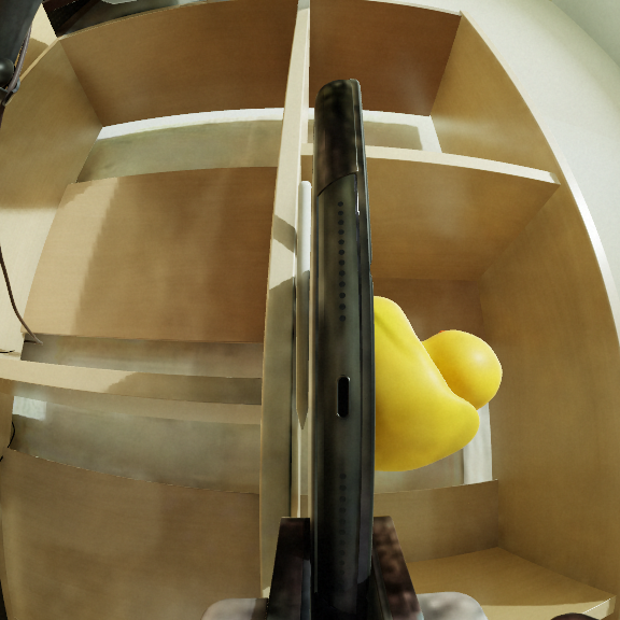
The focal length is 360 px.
**Next target pixel x=287, y=382: what gripper-frame move gets the fingertips there (centimeters)? Use signs: + is right and up and forward.**
[-2.3, 1.0, 13.0]

**In the left-right direction, how far is pixel x=437, y=337 from the fingers (centimeters)? Positive means right.**
4.3

**Pixel x=524, y=308 is the target. How far do I shift sideways and vertically to align (centimeters)? Positive means right and up.**
[23.3, 4.7]

**Is the gripper going to be short of pixel x=524, y=308 even after moving 21 centimeters in the direction it points? Reply YES or NO.**
YES

**Based on the wrist camera, what up or down move of the end effector aligns it with pixel x=437, y=337 (centimeters)? Positive means up.**
4.5

